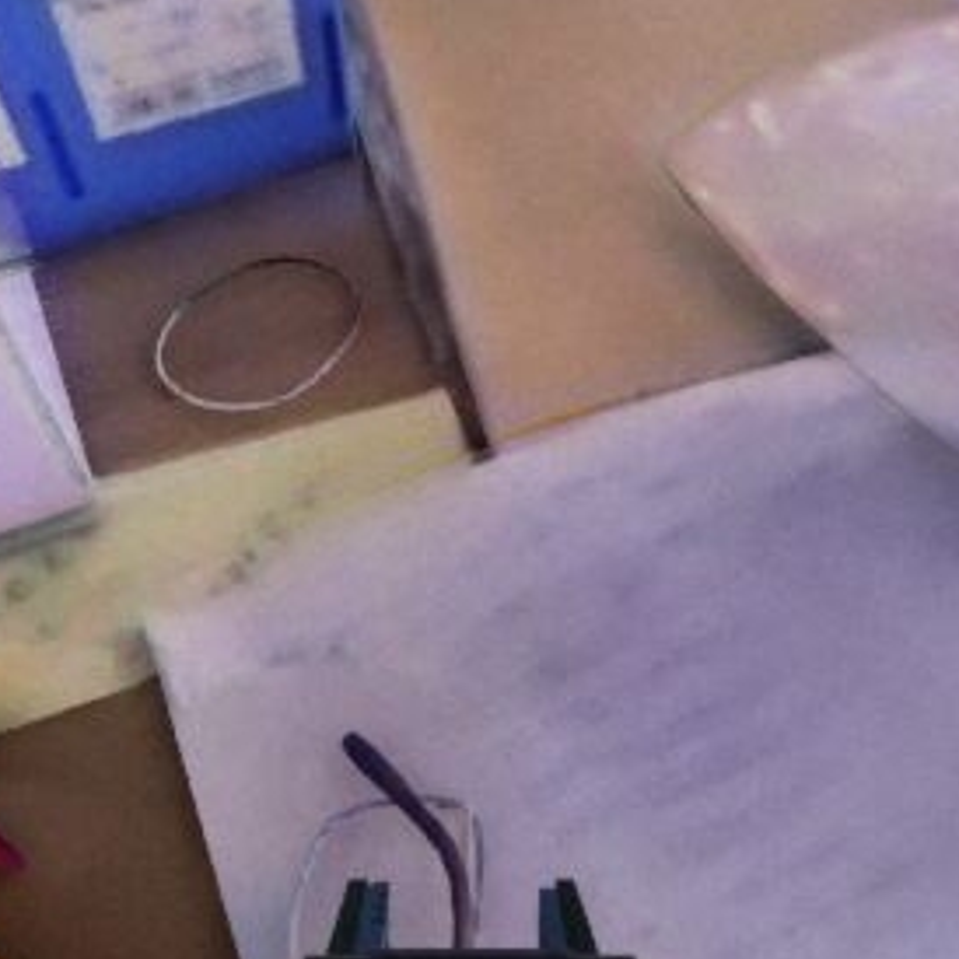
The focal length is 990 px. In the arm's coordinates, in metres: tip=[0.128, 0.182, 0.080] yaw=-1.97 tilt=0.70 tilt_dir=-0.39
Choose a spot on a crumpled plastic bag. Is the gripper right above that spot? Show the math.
Crumpled plastic bag: at (887, 194)
Spot straight below the gripper: (461, 955)
Offset right in the picture ≈ 0.127 m
Offset up in the picture ≈ 0.206 m
Picture right, in the arm's axes = (cos(yaw), sin(yaw)) = (cos(-1.97), sin(-1.97)) = (-0.389, -0.921)
Picture up, in the arm's axes = (-sin(yaw), cos(yaw)) = (0.921, -0.389)
Move = offset right × picture right + offset up × picture up = 0.127 × (-0.389, -0.921) + 0.206 × (0.921, -0.389) = (0.140, -0.197) m
New position = tip + move = (0.128, 0.182) + (0.140, -0.197) = (0.268, -0.015) m
Length of the move = √(0.140² + (-0.197)²) = 0.242 m
Lined up (within 0.02 m)? 0.242 ≥ 0.02, so no
